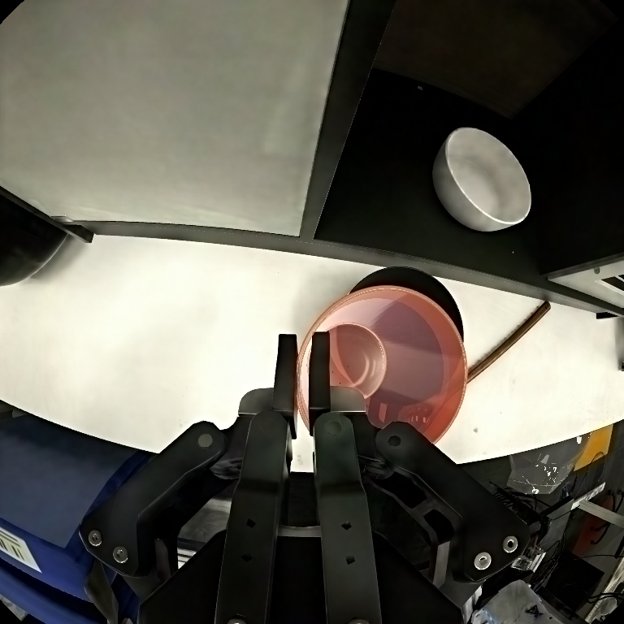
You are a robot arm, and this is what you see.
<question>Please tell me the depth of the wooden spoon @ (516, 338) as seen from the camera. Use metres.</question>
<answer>0.345m</answer>
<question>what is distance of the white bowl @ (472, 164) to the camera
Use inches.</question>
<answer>11.2in</answer>
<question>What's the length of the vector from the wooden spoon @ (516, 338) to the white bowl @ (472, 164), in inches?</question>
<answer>9.6in</answer>
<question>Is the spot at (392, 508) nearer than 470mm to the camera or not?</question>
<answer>no</answer>
